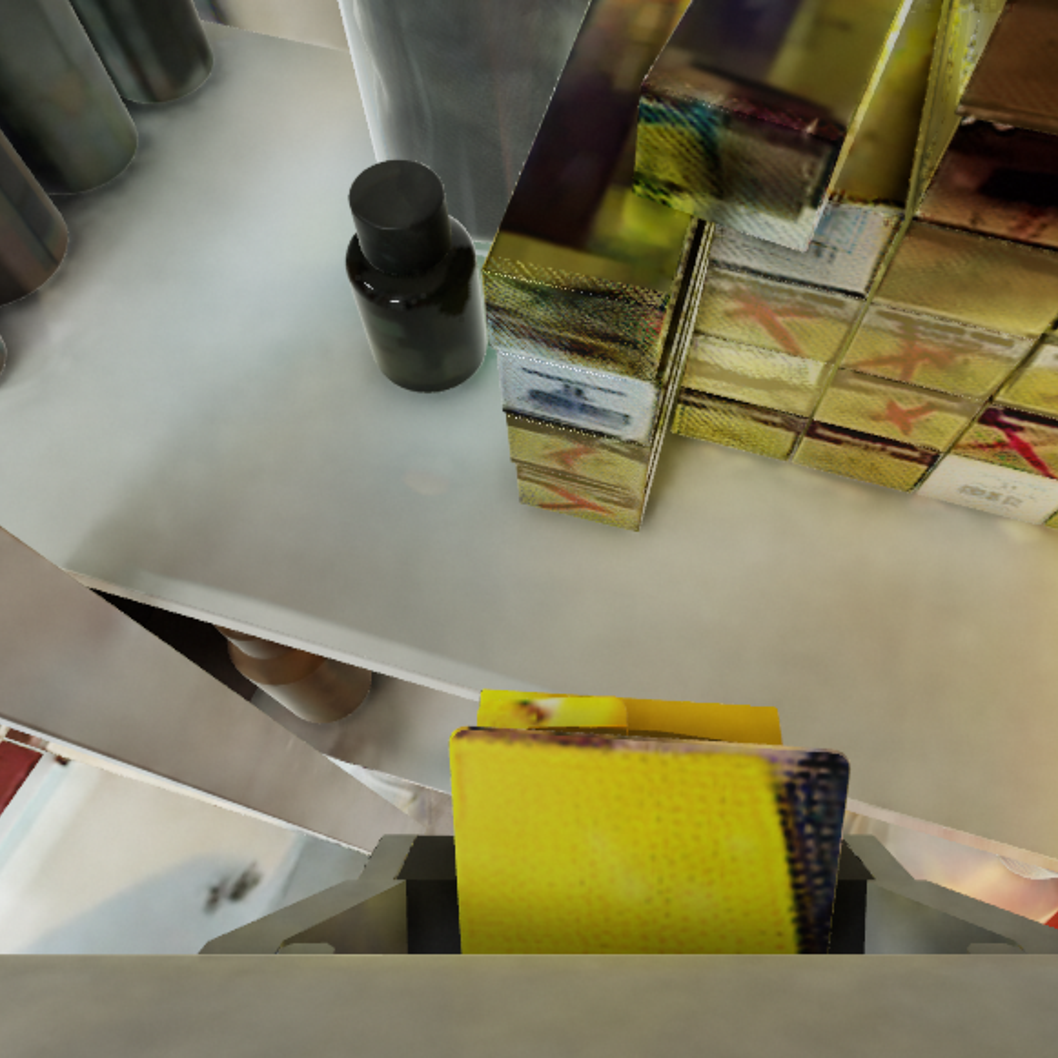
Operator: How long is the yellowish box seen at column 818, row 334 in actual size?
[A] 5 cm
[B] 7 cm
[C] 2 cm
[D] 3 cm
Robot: A
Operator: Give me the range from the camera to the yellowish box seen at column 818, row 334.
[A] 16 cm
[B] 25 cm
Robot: B
